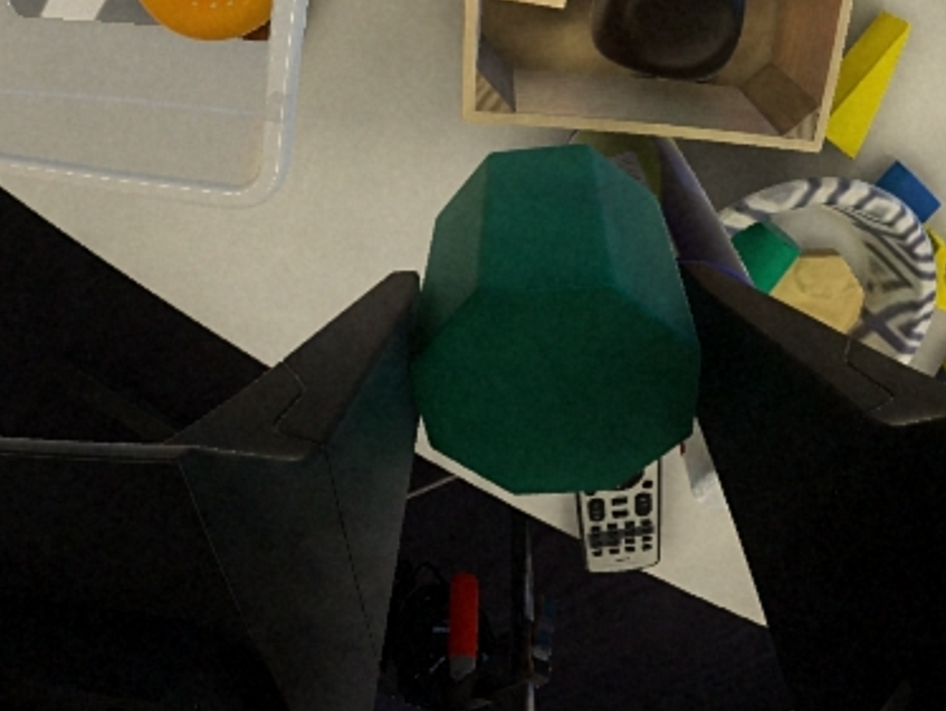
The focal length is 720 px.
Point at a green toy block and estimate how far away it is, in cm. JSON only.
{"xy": [562, 368], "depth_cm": 8.9}
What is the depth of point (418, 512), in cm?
158.6
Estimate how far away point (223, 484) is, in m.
0.041
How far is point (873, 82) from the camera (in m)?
0.257
